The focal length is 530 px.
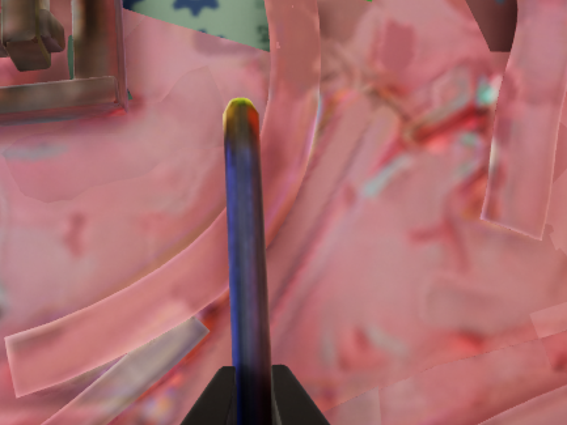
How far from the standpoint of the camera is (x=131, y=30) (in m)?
0.149

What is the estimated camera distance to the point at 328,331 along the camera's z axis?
13.5 cm

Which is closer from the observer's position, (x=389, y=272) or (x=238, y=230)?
(x=238, y=230)

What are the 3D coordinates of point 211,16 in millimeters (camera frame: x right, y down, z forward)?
(-21, -56, 152)

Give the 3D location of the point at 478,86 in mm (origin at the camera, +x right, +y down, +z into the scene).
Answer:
(54, -35, 152)

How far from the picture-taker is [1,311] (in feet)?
0.430

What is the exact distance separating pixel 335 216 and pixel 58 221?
0.073 m

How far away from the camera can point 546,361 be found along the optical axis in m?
0.136

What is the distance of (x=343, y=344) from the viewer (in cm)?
13.4

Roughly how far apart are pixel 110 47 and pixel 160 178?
0.036m

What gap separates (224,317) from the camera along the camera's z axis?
0.440 feet

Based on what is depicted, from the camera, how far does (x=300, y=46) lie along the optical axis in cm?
14.2

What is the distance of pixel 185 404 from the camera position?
0.424ft

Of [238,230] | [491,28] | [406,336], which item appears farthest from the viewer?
[491,28]

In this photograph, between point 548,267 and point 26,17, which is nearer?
point 26,17

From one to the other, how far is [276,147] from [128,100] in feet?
0.142

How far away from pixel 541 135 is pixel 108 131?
11.5 centimetres

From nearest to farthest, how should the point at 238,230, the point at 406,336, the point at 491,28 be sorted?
1. the point at 238,230
2. the point at 406,336
3. the point at 491,28

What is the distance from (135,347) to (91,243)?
1.17 inches

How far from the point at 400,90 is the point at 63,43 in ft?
0.288

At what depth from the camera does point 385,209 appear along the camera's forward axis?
142 millimetres

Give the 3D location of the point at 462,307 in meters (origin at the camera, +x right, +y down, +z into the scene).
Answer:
(0.046, 0.025, 0.138)
